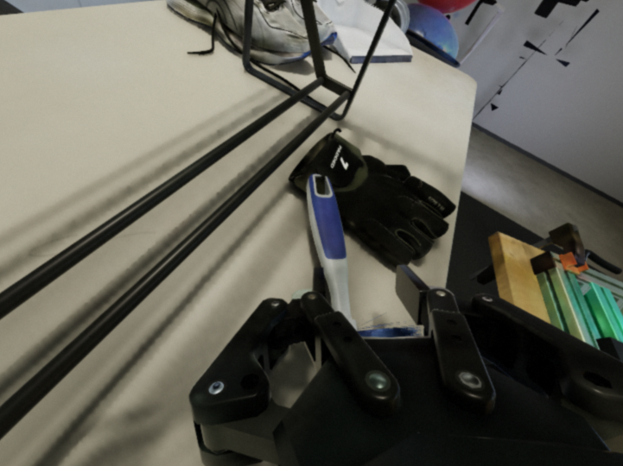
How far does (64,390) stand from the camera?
0.13m

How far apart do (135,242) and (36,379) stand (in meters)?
0.10

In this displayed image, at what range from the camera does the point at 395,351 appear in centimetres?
8.9

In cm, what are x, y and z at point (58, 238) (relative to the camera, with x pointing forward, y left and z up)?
(16.5, 18.2, -0.4)

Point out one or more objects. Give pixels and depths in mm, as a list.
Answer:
- black glove (407,209): 244 mm
- black wire rack (48,376): 96 mm

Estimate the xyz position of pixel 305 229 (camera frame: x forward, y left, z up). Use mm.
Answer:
(231, 7, 3)

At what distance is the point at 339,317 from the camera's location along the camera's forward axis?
3.88 inches

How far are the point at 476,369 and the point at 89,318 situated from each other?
7.99 inches

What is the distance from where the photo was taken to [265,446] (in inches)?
2.65

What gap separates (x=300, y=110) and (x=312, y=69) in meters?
0.15

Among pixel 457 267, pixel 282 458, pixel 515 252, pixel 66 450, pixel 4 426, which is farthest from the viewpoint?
pixel 457 267

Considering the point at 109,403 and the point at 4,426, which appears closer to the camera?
the point at 4,426

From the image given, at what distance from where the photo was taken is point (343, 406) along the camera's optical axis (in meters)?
0.07

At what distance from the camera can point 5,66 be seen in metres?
0.24

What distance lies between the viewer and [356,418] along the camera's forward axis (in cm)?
6.6

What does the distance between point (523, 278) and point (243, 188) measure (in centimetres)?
58.5

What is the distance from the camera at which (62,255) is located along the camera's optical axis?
0.392 feet
